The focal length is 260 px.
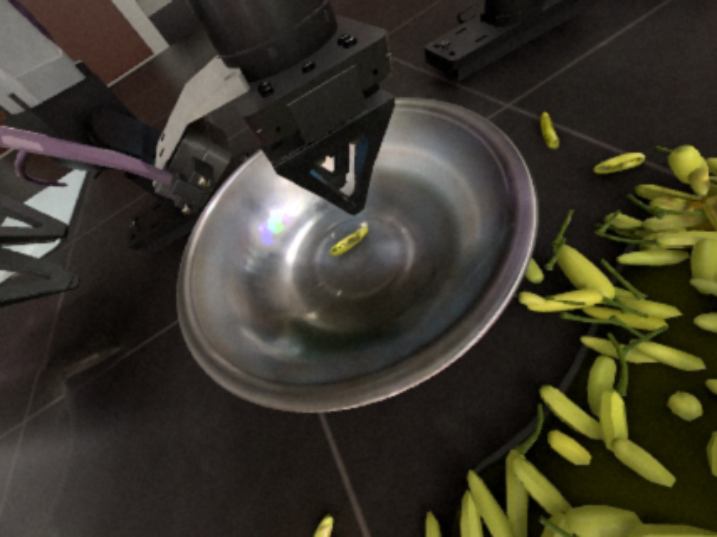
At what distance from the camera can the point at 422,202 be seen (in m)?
0.256

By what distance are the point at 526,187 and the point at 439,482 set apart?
186mm

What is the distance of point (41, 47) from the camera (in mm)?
190

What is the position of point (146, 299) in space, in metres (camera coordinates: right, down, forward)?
(-0.276, 0.040, 0.326)

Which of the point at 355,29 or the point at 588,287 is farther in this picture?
the point at 588,287

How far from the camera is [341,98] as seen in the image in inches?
4.13

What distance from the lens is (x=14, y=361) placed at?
347mm

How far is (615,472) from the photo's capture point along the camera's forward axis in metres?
0.121

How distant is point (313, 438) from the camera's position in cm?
19.2

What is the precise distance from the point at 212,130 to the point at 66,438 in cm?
35.5

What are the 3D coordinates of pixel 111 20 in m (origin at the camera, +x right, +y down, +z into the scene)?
(-0.956, -0.957, 0.964)

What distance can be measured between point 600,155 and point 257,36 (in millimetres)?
288

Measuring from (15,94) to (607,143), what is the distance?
18.98 inches

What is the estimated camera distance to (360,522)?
0.162m

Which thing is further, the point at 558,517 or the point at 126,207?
the point at 126,207

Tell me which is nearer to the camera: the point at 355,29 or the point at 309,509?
the point at 355,29

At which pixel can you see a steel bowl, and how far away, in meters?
(257, 296), 0.244 meters

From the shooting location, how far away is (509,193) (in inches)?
6.30
